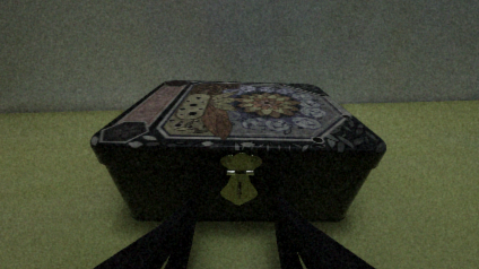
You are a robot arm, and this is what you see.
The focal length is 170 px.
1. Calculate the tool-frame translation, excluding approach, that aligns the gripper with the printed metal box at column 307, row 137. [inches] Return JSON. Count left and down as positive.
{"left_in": -1.7, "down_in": -1.6}
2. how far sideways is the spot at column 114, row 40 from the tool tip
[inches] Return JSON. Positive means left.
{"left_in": 6.7}
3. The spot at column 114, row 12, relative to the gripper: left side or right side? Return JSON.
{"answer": "left"}
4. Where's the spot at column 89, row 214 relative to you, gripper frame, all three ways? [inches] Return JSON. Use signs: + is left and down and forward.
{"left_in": 4.3, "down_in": 0.9, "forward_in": 0.6}
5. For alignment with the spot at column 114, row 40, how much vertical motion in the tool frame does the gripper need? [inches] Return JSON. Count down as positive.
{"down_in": -4.4}
